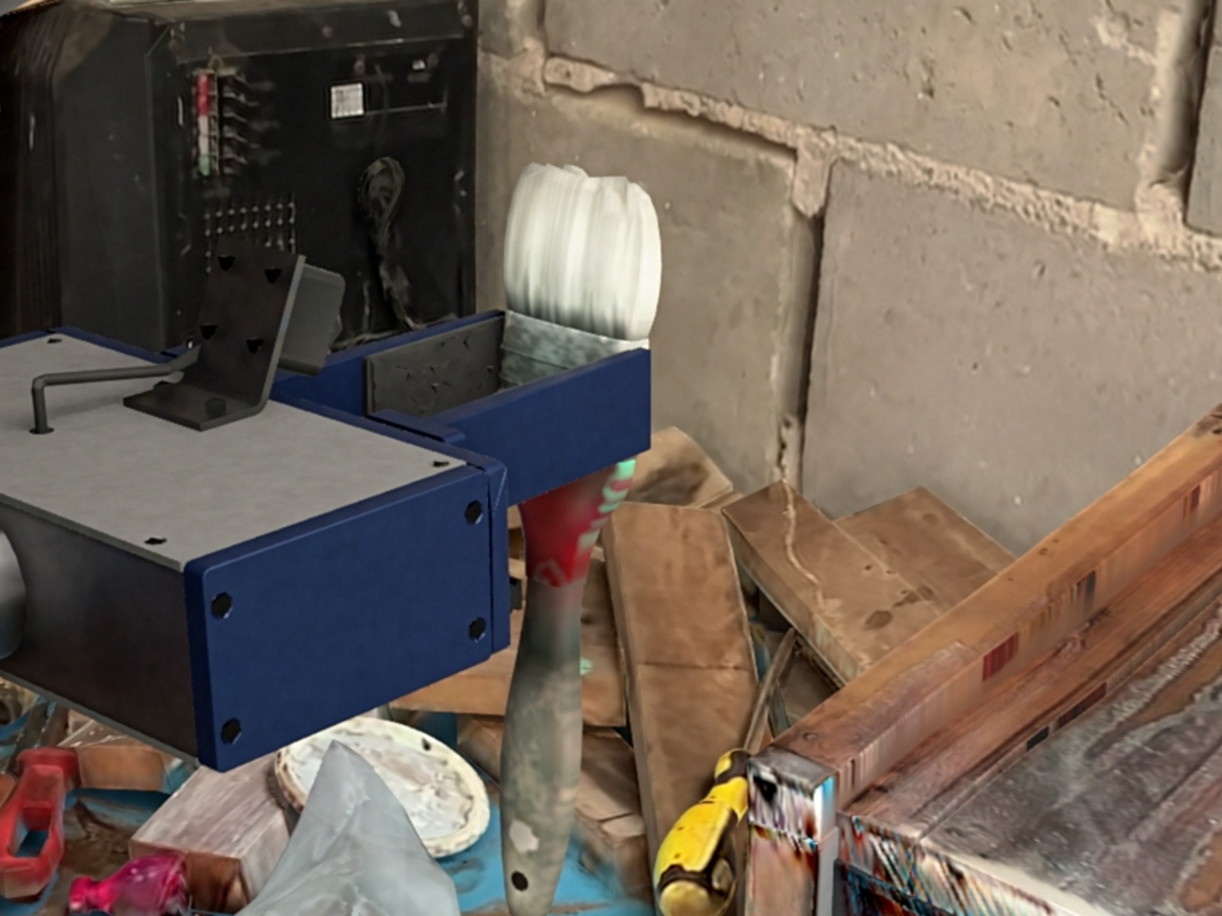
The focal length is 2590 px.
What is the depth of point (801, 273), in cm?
128.6
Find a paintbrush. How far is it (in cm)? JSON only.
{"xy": [560, 518], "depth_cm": 67.8}
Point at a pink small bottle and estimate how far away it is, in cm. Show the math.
Pixel: (170, 899)
Endpoints: (68, 897), (189, 887)
Size in pixels = √((189 − 68)² + (897 − 887)²) = 121 px
True size ≈ 4.8 cm
Distance from the camera = focal length × true size ÷ size in pixels = 2590 × 4.8 ÷ 121 = 102.7 cm
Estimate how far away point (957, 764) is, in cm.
65.4
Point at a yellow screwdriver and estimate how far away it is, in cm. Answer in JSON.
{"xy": [707, 880], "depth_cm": 96.7}
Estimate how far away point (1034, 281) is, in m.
1.178
